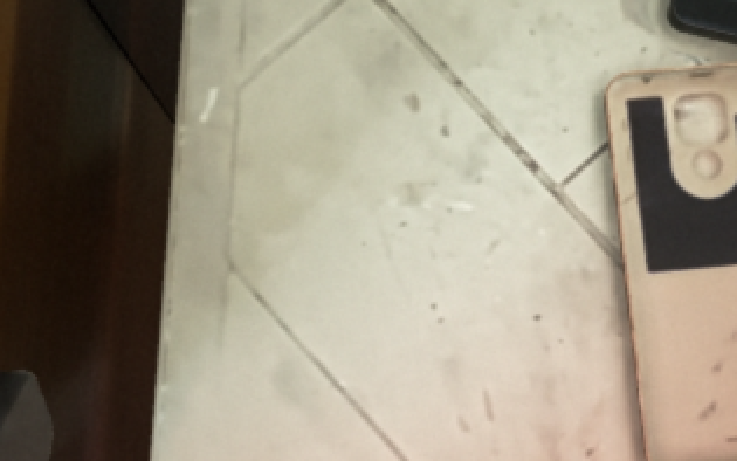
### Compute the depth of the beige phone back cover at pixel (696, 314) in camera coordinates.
I'd estimate 36.5 cm.

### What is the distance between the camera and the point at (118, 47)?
Somewhere near 61.3 cm.

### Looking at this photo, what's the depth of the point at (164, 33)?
The depth is 74.2 cm.

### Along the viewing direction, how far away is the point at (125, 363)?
It's 64.9 cm away.

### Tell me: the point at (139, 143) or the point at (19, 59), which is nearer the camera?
The point at (19, 59) is the nearer one.

